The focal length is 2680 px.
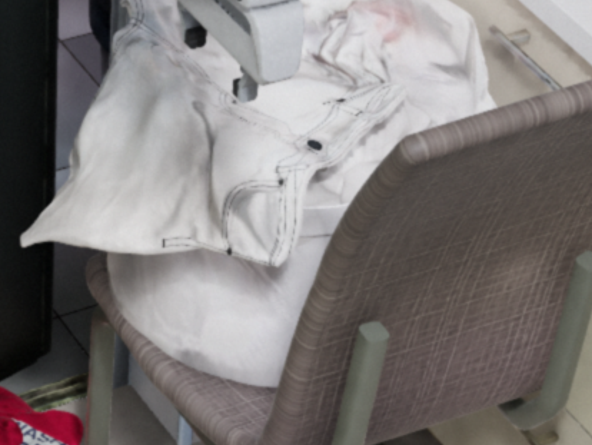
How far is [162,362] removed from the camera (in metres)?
3.022

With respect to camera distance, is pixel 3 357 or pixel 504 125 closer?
pixel 504 125

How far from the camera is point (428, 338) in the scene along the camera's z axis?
2.850m

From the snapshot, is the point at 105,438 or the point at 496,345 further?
the point at 105,438

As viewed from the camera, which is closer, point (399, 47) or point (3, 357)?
point (399, 47)

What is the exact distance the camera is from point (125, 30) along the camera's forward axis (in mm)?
2870

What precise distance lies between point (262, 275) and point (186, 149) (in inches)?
7.15

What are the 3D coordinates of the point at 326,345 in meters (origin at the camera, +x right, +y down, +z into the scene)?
(0.032, 0.126, 2.762)

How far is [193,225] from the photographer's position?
9.249 ft

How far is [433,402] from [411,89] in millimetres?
343

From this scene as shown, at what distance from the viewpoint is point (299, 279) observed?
290.9 cm

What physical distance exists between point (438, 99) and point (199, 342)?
378 mm

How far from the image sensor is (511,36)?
9.680ft

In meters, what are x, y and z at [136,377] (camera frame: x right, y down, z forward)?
(-0.211, 0.204, 3.549)

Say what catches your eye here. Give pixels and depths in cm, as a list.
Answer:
- chair [501,242]: 278.6 cm

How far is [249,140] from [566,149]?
0.358 m

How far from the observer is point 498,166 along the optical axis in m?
2.605

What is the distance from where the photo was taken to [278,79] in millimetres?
2315
